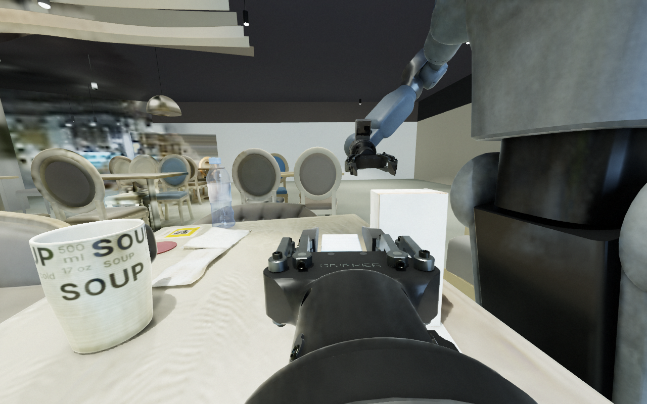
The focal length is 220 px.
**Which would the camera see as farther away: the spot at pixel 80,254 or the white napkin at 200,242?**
The white napkin at 200,242

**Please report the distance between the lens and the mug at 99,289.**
22.8cm

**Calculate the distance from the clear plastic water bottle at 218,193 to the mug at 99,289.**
44.1cm

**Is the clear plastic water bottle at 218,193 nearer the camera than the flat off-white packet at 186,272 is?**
No

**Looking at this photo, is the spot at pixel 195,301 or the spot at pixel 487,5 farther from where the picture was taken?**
The spot at pixel 195,301

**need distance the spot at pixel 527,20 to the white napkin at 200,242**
66.0cm

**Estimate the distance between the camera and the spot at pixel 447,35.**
46.0cm

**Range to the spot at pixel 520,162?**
27.2cm

